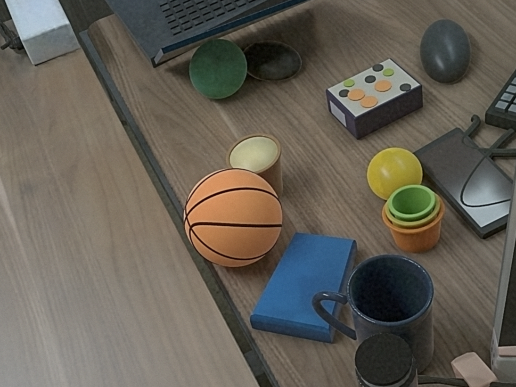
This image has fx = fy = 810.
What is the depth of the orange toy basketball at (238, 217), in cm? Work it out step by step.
Physical span ≈ 10.8 cm
Endpoints: (183, 217), (282, 217)
Span in pixels = 282 − 183 = 99 px
Depth = focal length × physical span / span in pixels = 810 × 10.8 / 99 = 88.4 cm
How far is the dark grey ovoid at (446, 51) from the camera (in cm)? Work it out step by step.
Physical span ≈ 6.9 cm
Endpoints: (419, 51), (471, 51)
Span in pixels = 471 − 419 = 52 px
Depth = focal length × physical span / span in pixels = 810 × 6.9 / 52 = 107.5 cm
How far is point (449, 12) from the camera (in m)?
1.183
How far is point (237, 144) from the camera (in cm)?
98.0
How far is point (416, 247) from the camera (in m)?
0.904
